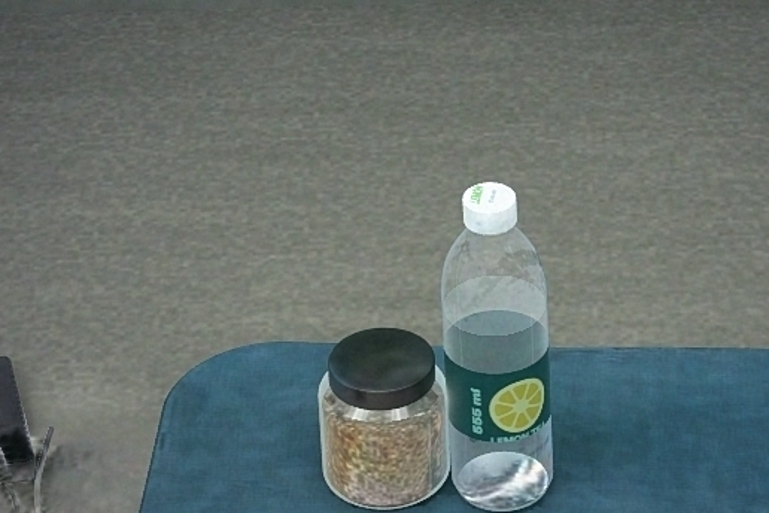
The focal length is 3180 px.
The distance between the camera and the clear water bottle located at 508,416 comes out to 1.91 m.
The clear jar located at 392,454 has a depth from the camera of 1.93 m.
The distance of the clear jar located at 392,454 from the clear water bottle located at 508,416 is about 0.08 m.
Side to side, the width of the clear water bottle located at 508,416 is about 0.06 m.
